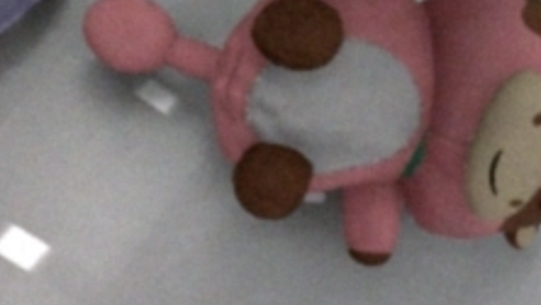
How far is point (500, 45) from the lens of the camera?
27.3cm

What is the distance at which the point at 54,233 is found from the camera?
0.324 metres

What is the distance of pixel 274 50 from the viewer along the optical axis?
25.3 centimetres

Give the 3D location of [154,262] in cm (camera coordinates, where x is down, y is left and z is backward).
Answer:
(4.7, 4.9, -33.1)

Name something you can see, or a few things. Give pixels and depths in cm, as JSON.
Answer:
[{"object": "pink doll", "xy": [459, 115], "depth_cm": 27.7}]

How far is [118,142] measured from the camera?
1.123ft

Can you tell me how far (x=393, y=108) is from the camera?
0.907ft

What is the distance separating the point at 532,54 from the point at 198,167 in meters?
0.163

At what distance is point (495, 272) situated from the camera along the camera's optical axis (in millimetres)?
374

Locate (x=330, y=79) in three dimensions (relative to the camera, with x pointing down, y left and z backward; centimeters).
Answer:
(-2.7, -2.2, -26.5)

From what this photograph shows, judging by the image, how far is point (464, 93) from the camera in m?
0.275

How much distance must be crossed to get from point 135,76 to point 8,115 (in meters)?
0.057

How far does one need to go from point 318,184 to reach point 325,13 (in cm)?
8.0

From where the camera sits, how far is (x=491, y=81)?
271mm
